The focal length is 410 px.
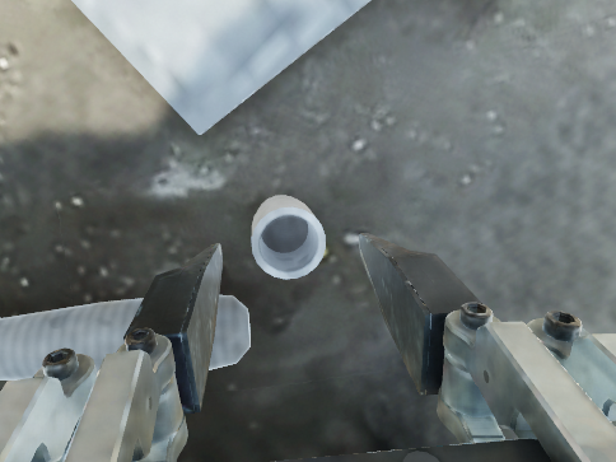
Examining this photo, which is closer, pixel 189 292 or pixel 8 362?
pixel 189 292

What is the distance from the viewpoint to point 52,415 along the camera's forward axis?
0.06 metres

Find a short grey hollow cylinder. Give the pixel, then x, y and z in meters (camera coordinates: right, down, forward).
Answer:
[283,224], at (-0.011, -0.003, 0.168)

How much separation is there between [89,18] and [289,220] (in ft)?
0.37

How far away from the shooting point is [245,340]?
0.17 meters

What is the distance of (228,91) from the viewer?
0.536 ft

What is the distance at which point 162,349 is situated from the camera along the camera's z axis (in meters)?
0.07

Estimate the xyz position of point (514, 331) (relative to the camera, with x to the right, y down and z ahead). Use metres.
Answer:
(0.030, 0.015, 0.064)

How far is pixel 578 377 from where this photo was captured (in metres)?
0.07

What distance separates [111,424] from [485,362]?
0.179 feet

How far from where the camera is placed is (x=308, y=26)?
0.16 m

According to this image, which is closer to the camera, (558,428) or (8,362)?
(558,428)

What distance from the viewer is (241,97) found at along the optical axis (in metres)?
0.17

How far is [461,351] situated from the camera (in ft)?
0.25

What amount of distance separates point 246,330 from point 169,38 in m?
0.12

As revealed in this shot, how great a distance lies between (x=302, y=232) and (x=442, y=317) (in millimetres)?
92

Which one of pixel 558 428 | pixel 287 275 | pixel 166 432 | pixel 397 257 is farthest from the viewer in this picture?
pixel 287 275

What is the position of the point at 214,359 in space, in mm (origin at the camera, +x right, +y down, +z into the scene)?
(-38, 51, 161)
